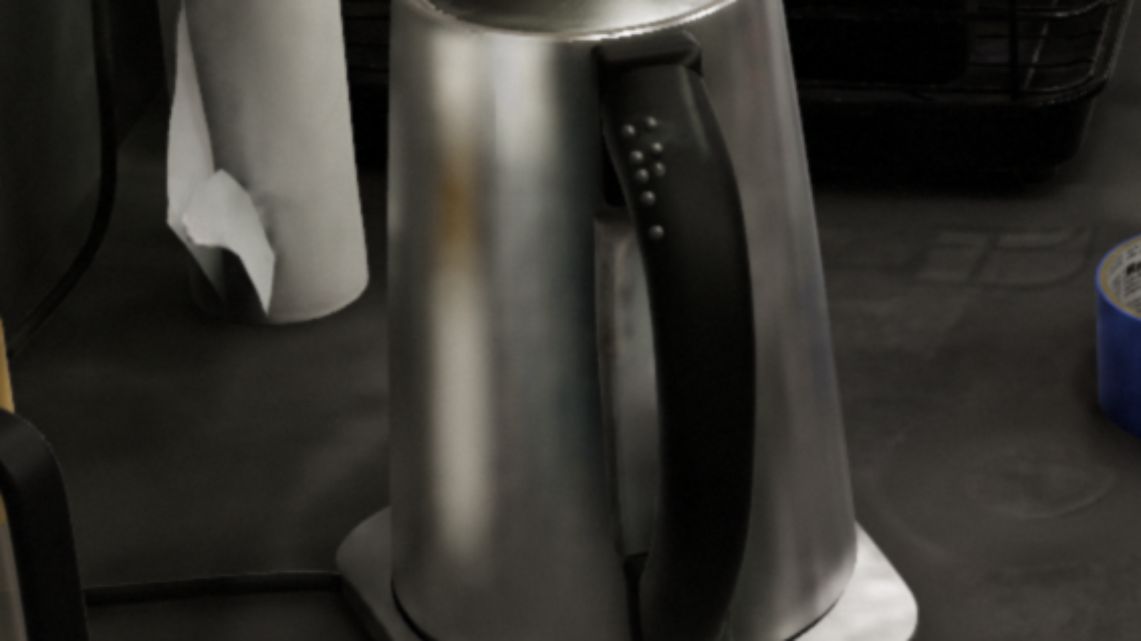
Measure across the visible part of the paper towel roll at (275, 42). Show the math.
Actual span ≈ 6.7 cm
Edges: (163, 54), (342, 36)
Span in pixels = sqrt((342 - 163)^2 + (54 - 36)^2) = 180 px
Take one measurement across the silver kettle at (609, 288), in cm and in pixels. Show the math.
Actual span ≈ 13.8 cm
Edges: (387, 313), (822, 265)
Span in pixels = sqrt((822 - 387)^2 + (313 - 265)^2) = 438 px
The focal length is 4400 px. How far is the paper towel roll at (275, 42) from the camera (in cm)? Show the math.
Distance from the camera = focal length * actual span / span in pixels = 4400 * 6.7 / 180 = 163.8 cm
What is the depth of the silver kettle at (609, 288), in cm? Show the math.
Distance from the camera = focal length * actual span / span in pixels = 4400 * 13.8 / 438 = 138.6 cm
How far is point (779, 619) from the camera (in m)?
1.400
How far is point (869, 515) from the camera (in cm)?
151.3
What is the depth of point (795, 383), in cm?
138.4
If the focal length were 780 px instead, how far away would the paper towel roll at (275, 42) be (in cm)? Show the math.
Distance from the camera = focal length * actual span / span in pixels = 780 * 6.7 / 180 = 29.0 cm
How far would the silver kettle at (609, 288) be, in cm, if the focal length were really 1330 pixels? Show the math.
Distance from the camera = focal length * actual span / span in pixels = 1330 * 13.8 / 438 = 41.9 cm
